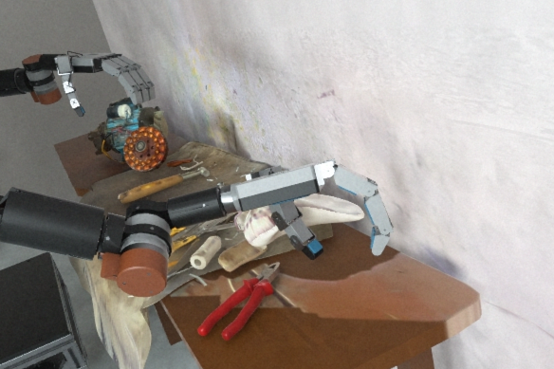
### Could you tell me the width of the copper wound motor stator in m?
0.13

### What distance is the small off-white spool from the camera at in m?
1.06

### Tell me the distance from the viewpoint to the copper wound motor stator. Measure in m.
1.67

